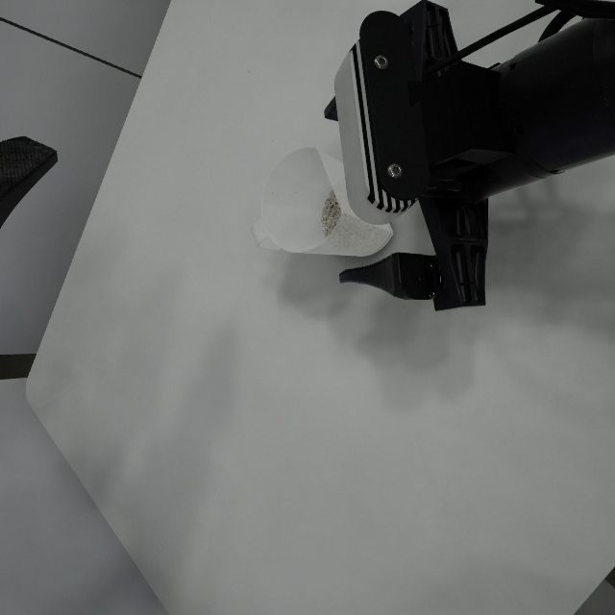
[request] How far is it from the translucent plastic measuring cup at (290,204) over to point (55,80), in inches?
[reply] Around 14.8 inches, point to point.
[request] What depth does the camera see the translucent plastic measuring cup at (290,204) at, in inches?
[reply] Somewhere near 17.1 inches.
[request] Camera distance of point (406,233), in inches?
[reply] It's roughly 17.1 inches from the lens.
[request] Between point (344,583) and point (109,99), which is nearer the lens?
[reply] That would be point (344,583).
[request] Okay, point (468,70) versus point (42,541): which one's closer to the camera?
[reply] Looks like point (468,70).
